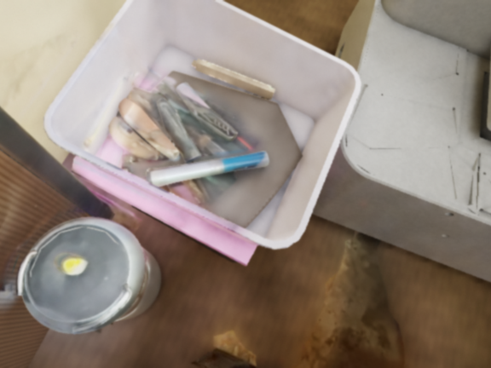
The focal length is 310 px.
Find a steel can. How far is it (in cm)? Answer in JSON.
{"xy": [135, 291], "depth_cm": 33.8}
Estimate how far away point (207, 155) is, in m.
0.425
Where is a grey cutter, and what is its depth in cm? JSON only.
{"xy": [193, 103], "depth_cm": 44.8}
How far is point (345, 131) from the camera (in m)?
0.408
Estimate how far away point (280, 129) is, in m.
0.472
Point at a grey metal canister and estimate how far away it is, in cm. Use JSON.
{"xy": [77, 275], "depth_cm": 32.4}
